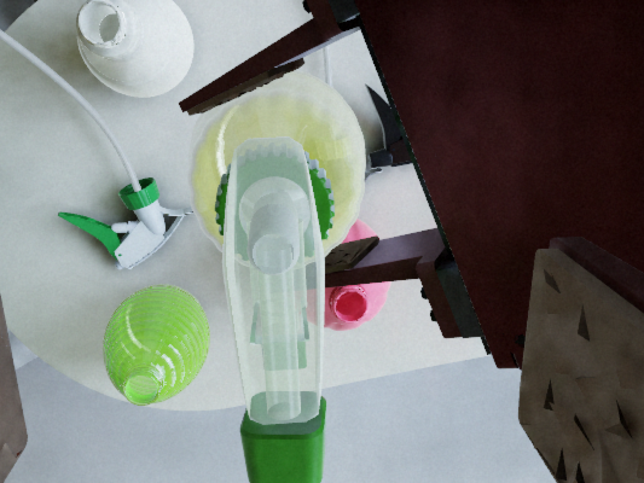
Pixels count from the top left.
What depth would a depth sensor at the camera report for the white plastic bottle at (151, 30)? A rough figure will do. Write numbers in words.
Thirty-eight centimetres
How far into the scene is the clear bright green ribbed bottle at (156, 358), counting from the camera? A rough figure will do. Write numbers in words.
Forty-two centimetres
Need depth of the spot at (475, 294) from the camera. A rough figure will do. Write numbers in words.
Seventeen centimetres
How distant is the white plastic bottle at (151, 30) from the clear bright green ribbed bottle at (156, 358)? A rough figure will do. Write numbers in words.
Twenty-two centimetres
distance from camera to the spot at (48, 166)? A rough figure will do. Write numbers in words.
Fifty centimetres
